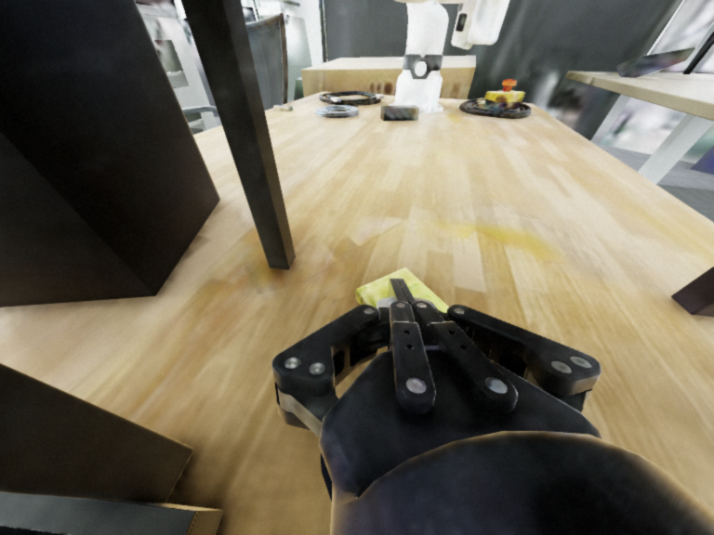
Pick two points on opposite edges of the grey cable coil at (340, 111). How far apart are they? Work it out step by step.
Real size ≈ 13.5 cm
Edges: (314, 111), (358, 111)
Size in pixels = 358 - 314 = 44 px
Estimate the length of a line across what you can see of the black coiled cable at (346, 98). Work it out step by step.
Real size ≈ 23.4 cm
Edges: (319, 98), (380, 98)
Size in pixels = 380 - 319 = 61 px
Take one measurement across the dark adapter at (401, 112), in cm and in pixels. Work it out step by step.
Real size ≈ 11.1 cm
Edges: (380, 113), (419, 112)
Size in pixels = sqrt((419 - 380)^2 + (113 - 112)^2) = 39 px
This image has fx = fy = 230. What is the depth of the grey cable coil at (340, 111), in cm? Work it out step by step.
Depth = focal length * real size / size in pixels = 230 * 13.5 / 44 = 70.6 cm
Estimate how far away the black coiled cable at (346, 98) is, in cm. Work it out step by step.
Depth = focal length * real size / size in pixels = 230 * 23.4 / 61 = 88.2 cm
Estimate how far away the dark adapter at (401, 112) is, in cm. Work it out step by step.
Depth = focal length * real size / size in pixels = 230 * 11.1 / 39 = 65.5 cm
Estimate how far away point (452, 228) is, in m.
0.272
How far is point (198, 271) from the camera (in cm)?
21.6
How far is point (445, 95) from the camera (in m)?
1.013
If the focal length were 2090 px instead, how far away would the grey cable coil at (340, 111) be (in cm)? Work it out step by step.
Depth = focal length * real size / size in pixels = 2090 * 13.5 / 44 = 641.2 cm
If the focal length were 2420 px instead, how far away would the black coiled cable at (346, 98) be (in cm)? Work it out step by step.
Depth = focal length * real size / size in pixels = 2420 * 23.4 / 61 = 928.3 cm
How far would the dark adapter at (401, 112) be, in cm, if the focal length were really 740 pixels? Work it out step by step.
Depth = focal length * real size / size in pixels = 740 * 11.1 / 39 = 210.6 cm
